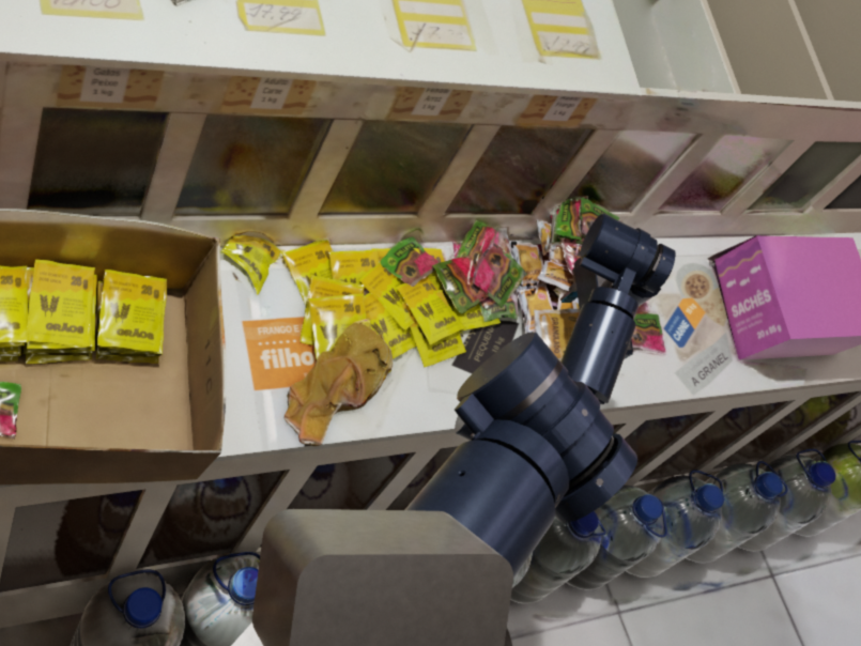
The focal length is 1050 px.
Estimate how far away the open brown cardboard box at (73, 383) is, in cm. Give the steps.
Physical span ≈ 32.5 cm
Edges: (73, 214), (73, 483)
Span in the image = 483 − 214 = 269 px
Distance from the camera = focal length × physical span / span in the image = 1050 × 32.5 / 269 = 126.9 cm
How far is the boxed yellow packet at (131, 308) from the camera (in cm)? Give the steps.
Physical span ≈ 10.1 cm
Edges: (128, 348), (135, 273)
Span in the image = √((135 − 128)² + (348 − 273)²) = 75 px
Distance from the camera = focal length × physical span / span in the image = 1050 × 10.1 / 75 = 141.4 cm
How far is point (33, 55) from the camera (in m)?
1.104
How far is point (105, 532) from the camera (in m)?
1.560
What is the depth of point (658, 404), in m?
1.767
